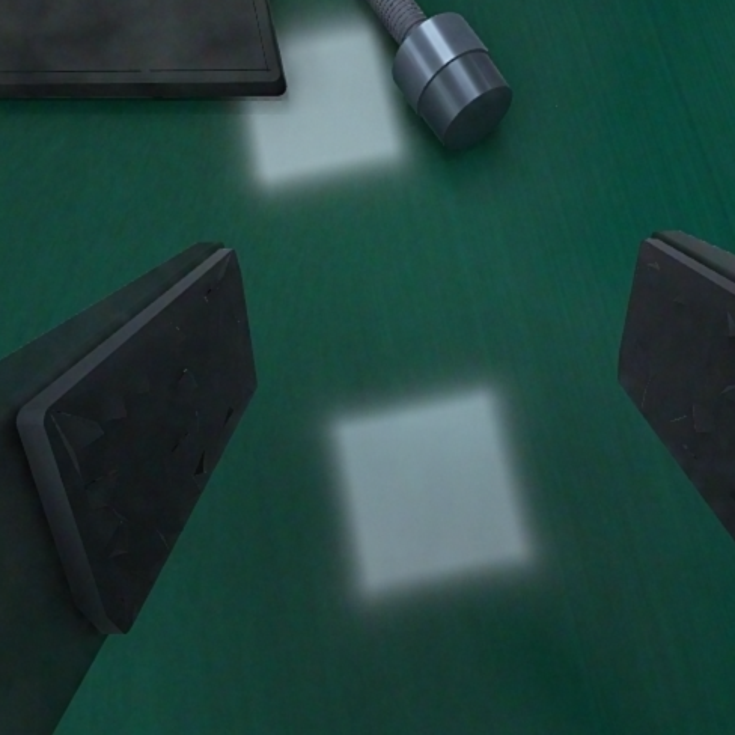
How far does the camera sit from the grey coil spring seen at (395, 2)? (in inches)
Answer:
6.8 inches from the camera.
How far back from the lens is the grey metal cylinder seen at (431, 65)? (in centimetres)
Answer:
Roughly 15.9 centimetres.
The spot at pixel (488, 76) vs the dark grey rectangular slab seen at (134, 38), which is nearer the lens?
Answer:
It looks like the spot at pixel (488, 76) is nearer.
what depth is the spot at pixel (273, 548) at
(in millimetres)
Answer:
The spot at pixel (273, 548) sits about 179 millimetres away.
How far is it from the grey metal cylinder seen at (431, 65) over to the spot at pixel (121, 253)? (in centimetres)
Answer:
Looks like 13.3 centimetres.
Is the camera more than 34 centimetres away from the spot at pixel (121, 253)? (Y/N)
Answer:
N
